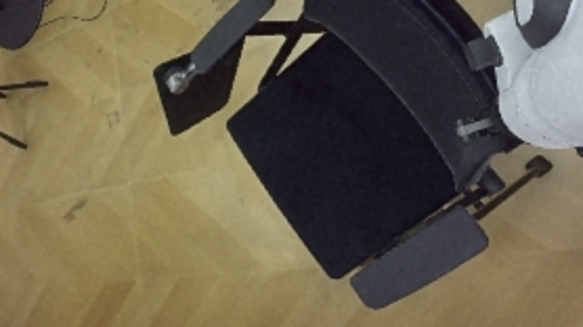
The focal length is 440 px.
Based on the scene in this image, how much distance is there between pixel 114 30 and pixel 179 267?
3.533 ft

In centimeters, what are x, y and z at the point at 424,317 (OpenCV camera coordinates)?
(37.0, 44.8, 137.9)

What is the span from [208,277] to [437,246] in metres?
1.105

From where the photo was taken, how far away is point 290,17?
5.073ft

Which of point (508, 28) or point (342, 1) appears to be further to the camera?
point (342, 1)

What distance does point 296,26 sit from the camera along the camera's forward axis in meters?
0.933

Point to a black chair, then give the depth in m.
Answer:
[336,154], 0.983 m

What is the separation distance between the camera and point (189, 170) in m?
1.678

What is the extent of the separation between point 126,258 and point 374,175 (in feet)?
4.128

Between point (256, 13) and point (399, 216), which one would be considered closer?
point (256, 13)

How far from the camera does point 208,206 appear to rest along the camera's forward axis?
1.644 m

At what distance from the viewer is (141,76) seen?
177.7cm

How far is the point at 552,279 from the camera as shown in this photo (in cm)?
127.8

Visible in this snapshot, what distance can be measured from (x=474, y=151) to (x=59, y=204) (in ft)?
6.148

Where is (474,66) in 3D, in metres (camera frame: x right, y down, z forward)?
(0.171, -0.095, 0.459)

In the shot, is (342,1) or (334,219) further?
(334,219)

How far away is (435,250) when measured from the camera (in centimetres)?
72.1

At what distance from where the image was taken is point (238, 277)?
1594 mm
